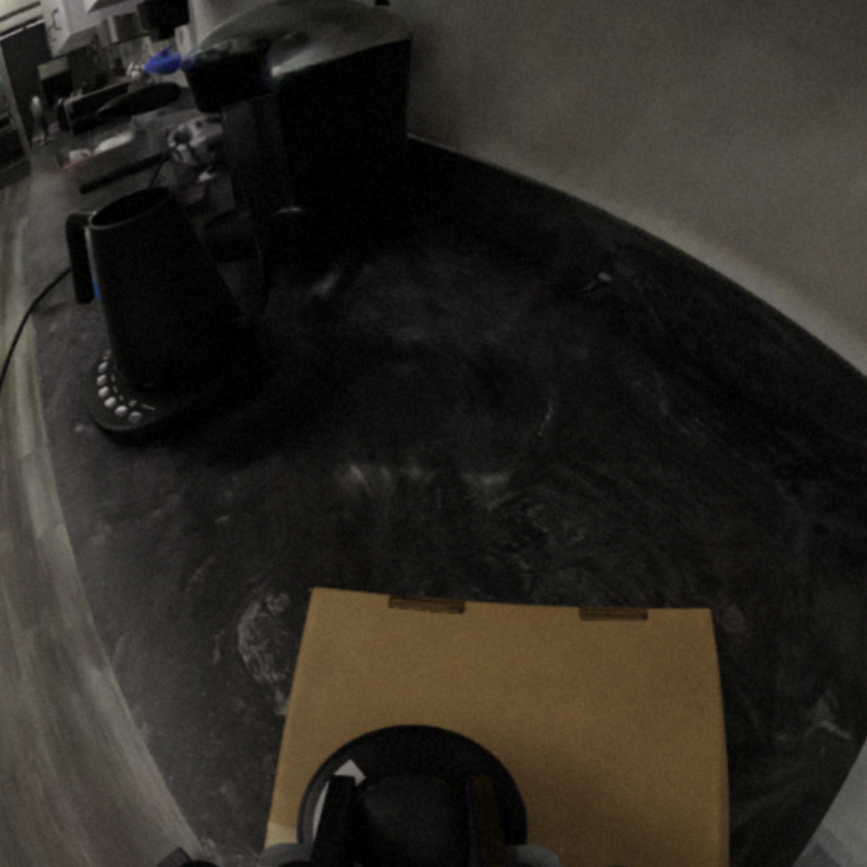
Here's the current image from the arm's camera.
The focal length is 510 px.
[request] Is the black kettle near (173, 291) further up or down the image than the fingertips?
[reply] up
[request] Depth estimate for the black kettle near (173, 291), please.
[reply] ~362 mm
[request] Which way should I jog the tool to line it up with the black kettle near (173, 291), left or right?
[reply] left
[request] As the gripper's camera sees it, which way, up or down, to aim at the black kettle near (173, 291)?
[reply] up
